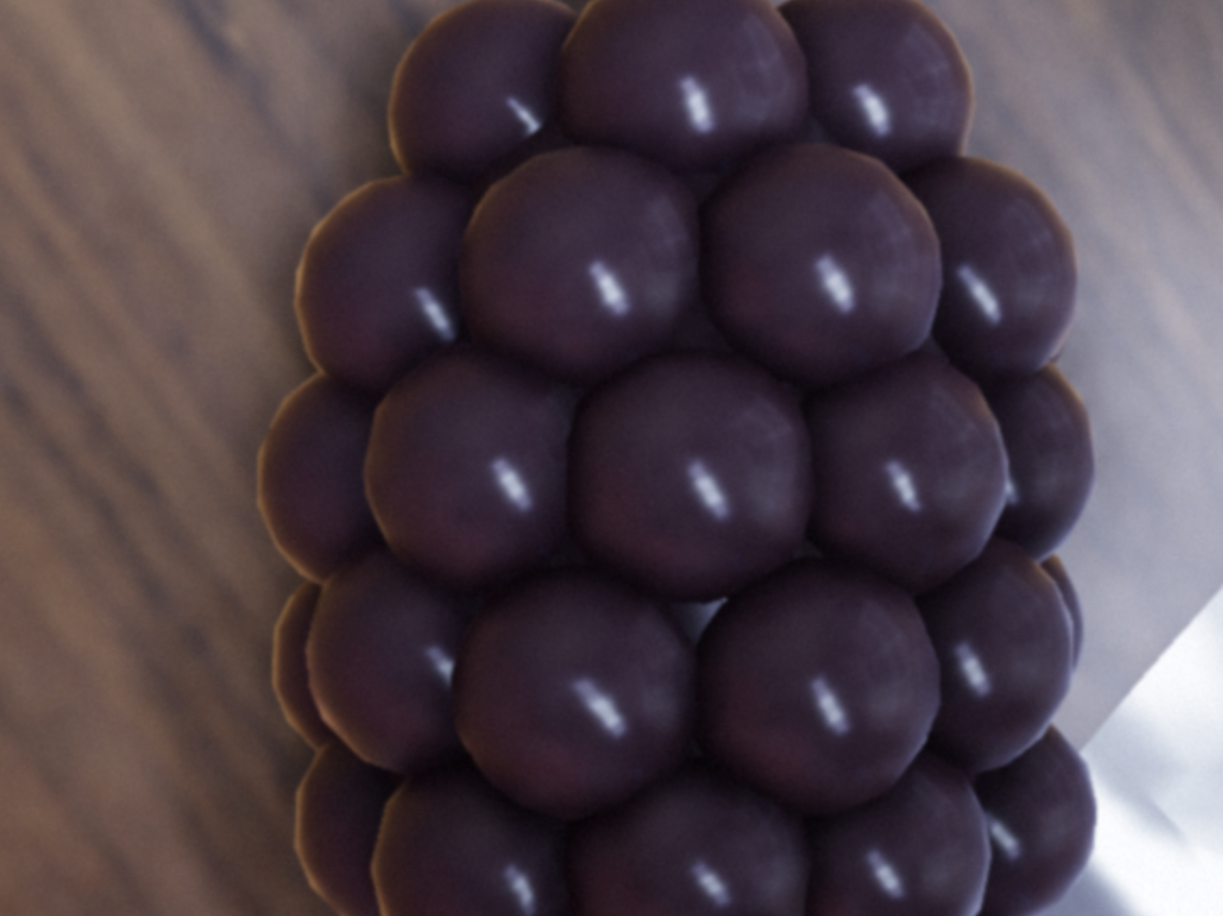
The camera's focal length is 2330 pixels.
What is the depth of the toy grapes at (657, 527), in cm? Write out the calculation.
Actual size ≈ 5.7 cm
Opposite edges: (270, 530), (1074, 525)
Size in the image = √((1074 − 270)² + (530 − 525)²) = 804 px
Depth = focal length × actual size / size in the image = 2330 × 5.7 / 804 = 16.5 cm
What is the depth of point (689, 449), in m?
0.15
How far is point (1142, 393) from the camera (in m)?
0.21
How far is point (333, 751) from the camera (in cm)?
17.1
